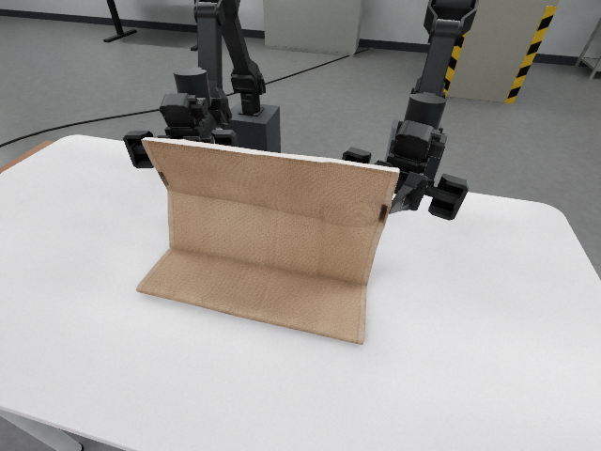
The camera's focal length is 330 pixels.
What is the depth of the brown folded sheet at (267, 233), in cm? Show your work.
Actual size ~ 33.2 cm
Endpoints: (168, 214), (374, 255)
Size in pixels = sqrt((374 - 168)**2 + (255 - 214)**2) = 210 px
Depth = focal length * actual size / size in pixels = 330 * 33.2 / 210 = 52.2 cm
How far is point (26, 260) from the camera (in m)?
0.543
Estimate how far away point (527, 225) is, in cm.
63.4
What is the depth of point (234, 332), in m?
0.453
